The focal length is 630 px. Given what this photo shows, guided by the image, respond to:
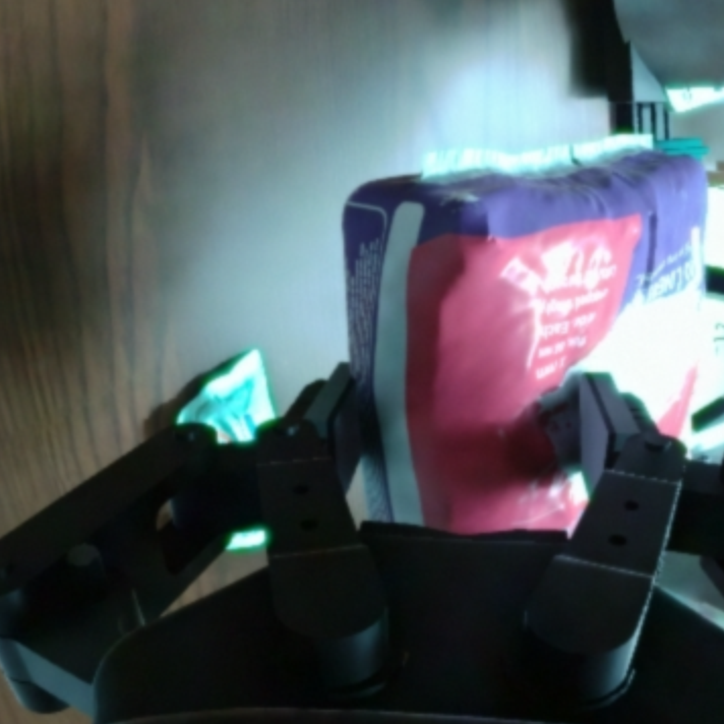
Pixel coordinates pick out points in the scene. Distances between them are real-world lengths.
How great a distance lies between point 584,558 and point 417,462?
0.209 feet

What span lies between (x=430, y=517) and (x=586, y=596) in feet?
0.26

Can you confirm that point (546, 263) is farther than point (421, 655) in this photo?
Yes

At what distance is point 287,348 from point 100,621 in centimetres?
32.4

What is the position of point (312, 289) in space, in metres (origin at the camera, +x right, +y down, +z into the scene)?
(-0.032, -0.045, 0.396)

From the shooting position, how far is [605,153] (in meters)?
0.17

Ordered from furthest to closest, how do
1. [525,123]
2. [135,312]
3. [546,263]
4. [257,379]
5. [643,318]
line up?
[525,123]
[257,379]
[135,312]
[643,318]
[546,263]

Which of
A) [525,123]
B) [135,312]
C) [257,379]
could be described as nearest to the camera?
[135,312]

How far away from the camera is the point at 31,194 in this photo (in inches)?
11.85

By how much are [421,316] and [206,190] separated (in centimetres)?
26.6

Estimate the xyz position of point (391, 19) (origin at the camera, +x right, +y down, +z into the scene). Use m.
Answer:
(0.015, -0.221, 0.366)

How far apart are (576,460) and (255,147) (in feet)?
0.92

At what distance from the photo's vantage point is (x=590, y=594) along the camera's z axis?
6.2cm

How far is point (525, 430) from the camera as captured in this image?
13.4cm

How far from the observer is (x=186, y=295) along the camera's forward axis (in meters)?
0.36

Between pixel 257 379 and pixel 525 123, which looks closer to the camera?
pixel 257 379

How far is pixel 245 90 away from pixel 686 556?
52.4 centimetres

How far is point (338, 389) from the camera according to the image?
141 mm

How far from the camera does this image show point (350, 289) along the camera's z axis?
14.1 cm

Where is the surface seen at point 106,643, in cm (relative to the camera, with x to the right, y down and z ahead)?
(-3.5, 3.8, 7.5)

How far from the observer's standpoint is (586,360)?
145mm

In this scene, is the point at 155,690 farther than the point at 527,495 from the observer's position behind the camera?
No

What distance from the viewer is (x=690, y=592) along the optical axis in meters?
0.52
